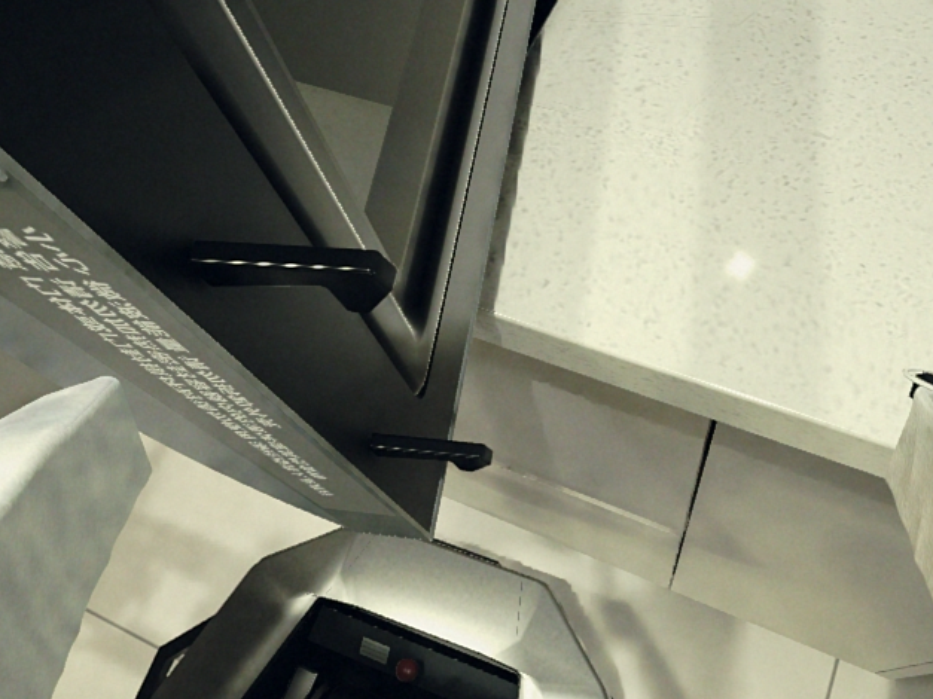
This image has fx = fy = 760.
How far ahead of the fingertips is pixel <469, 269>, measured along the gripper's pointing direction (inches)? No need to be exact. 9in ahead.
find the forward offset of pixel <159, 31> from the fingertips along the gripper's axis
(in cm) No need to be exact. 6cm forward.
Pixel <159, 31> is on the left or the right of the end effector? The answer is left.
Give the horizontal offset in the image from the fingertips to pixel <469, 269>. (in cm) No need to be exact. Roughly 3cm to the left for pixel <469, 269>.
